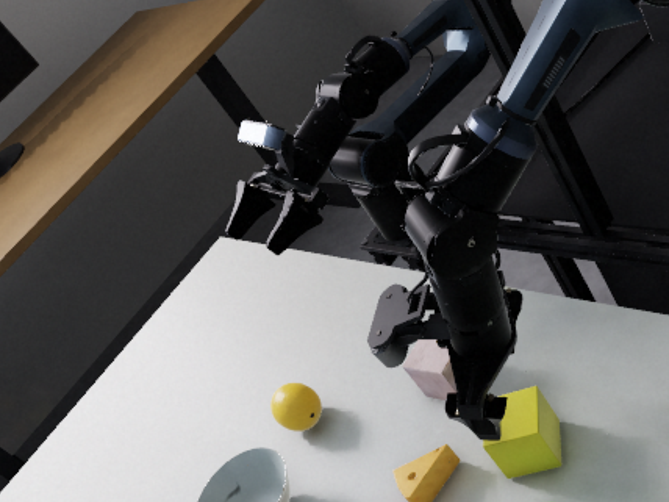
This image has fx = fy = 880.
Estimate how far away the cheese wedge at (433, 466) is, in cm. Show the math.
Real span ≈ 7.2 cm
Endpoints: (403, 497), (451, 448)
Span in the image = √((451 - 403)² + (497 - 448)²) = 69 px
Distance from the camera = focal length × real span / span in the image = 880 × 7.2 / 69 = 91.8 cm
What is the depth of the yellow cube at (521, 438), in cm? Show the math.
Real span ≈ 8.4 cm
Endpoints: (511, 392), (530, 473)
Span in the image = √((530 - 511)² + (473 - 392)²) = 83 px
Distance from the camera = focal length × real span / span in the image = 880 × 8.4 / 83 = 89.1 cm
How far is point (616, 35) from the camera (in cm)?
139.2
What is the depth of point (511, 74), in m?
0.65
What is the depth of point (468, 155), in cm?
66.0
